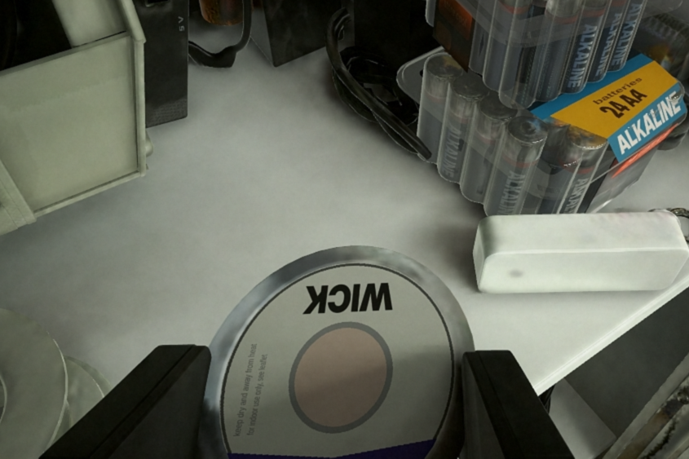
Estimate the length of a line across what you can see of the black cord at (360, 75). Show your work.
Physical size ~ 6.4 cm
Endpoints: (326, 31), (423, 157)
Apparent size = sqrt((423 - 326)**2 + (157 - 31)**2) = 159 px
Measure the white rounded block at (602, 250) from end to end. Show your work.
Physical size ~ 7.1 cm
Endpoints: (473, 254), (688, 248)
Apparent size = sqrt((688 - 473)**2 + (254 - 248)**2) = 215 px
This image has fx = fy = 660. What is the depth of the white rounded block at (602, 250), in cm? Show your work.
Depth = focal length * physical size / apparent size = 660 * 7.1 / 215 = 21.8 cm
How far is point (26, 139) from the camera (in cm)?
19.3
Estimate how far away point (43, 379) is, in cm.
14.9
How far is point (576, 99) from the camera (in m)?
0.228
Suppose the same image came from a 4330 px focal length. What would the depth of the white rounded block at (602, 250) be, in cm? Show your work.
Depth = focal length * physical size / apparent size = 4330 * 7.1 / 215 = 143.0 cm
